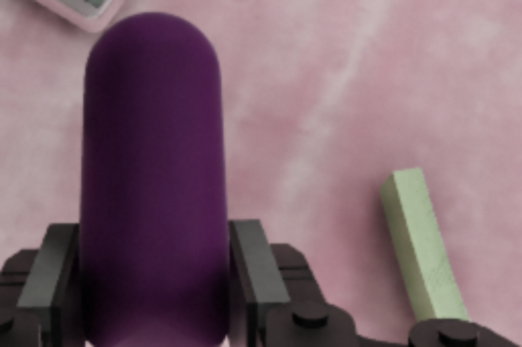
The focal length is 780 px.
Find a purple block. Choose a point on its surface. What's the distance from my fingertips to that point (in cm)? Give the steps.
Where the fingertips would meet: pixel (155, 282), depth ~ 14.7 cm
Purple block: pixel (177, 114), depth ~ 13.2 cm
Forward = object depth - fingertip depth = 13.2 - 14.7 = -1.5 cm
Right of the fingertips ~ 0.4 cm
Down from the fingertips ~ -3.2 cm
Straight-line distance = sqrt(forward**2 + right**2 + down**2) = sqrt((-1.5)**2 + 0.4**2 + (-3.2)**2) = 3.6 cm
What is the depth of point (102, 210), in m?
0.128
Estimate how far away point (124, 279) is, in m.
0.124
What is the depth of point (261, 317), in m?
0.115
